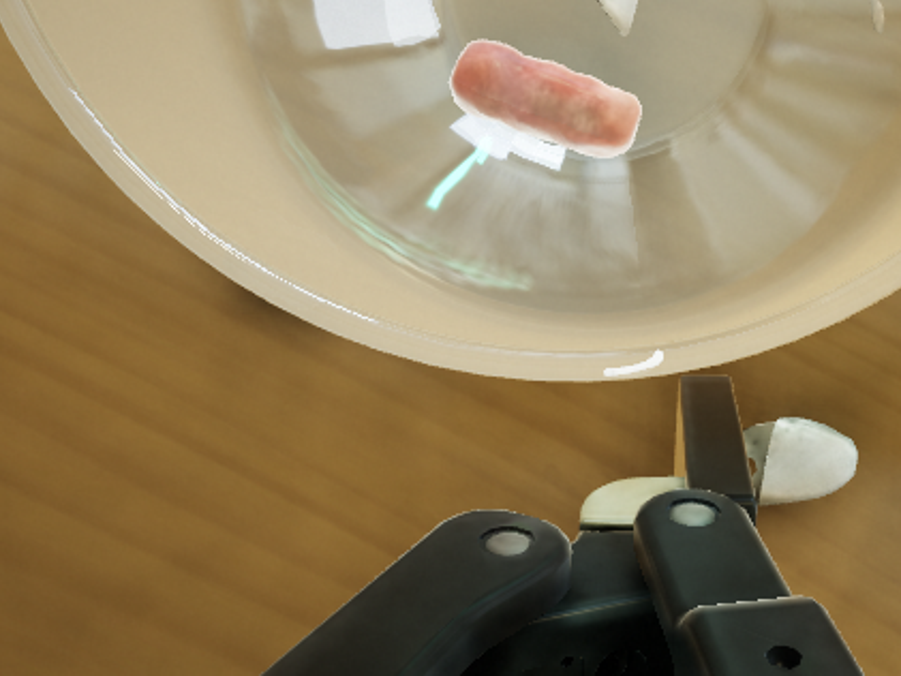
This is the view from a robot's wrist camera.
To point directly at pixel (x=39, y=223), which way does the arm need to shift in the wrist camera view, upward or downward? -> Up.
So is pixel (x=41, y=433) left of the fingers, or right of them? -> Left.
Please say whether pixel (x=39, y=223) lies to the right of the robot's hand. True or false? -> False.
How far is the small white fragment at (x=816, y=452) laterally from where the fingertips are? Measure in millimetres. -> Left 3 mm.
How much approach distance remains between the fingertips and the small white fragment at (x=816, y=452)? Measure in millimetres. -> Around 8 mm.
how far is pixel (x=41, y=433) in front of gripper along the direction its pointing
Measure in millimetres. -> Around 11 mm.
